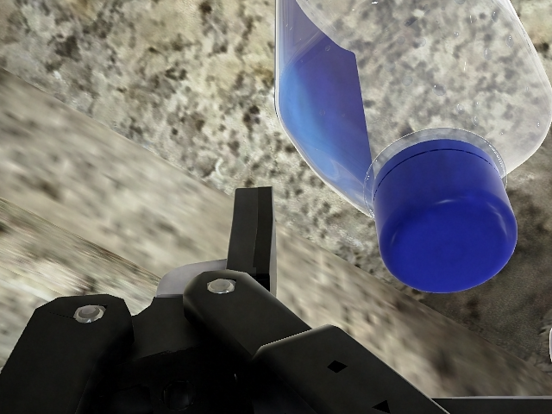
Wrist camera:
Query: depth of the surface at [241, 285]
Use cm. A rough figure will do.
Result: 12 centimeters.
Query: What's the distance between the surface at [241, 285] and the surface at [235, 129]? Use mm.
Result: 249 millimeters.
